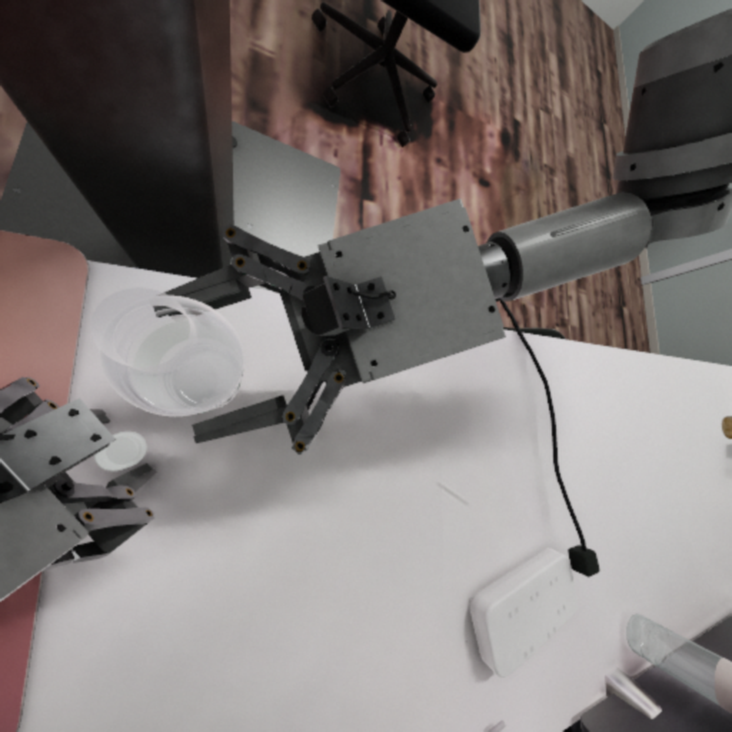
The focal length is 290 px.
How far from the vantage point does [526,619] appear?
38.1 centimetres

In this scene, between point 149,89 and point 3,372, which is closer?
point 149,89

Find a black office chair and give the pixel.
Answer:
(448, 25)

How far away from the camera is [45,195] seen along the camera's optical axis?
505mm

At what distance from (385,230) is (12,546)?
0.720ft

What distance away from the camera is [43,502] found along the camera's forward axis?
0.433ft

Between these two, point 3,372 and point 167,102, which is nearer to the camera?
point 167,102

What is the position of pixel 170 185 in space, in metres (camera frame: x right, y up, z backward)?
(-0.195, 0.180, -0.288)

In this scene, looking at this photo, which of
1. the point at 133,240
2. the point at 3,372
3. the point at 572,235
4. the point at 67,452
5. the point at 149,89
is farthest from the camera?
the point at 133,240

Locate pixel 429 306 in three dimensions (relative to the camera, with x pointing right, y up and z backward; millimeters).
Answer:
(39, 36, -176)

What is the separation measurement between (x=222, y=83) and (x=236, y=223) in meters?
0.399

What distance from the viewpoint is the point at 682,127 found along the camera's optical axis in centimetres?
15.7

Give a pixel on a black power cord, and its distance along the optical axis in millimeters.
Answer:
(582, 555), 415 millimeters

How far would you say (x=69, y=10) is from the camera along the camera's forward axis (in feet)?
0.531

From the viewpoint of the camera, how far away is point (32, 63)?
19.0 cm

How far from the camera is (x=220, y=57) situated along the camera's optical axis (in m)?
0.245

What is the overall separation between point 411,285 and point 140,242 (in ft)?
1.395

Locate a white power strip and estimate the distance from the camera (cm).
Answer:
(533, 606), 38.9 cm

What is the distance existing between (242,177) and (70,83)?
1.660ft

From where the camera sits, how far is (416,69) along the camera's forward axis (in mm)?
1347
